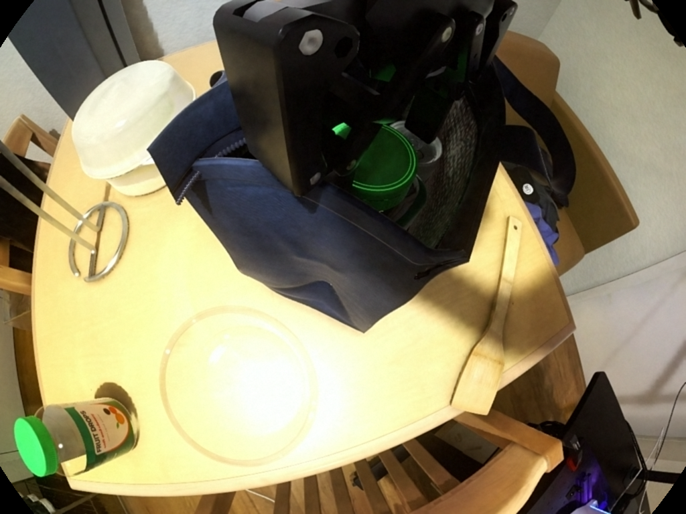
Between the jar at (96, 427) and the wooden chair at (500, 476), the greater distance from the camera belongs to the wooden chair.
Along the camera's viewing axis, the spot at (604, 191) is 0.672 m out.
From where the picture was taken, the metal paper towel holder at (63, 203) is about 0.225 m away.
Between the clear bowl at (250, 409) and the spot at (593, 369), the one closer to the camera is the clear bowl at (250, 409).
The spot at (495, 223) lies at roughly 0.384 m from the camera.
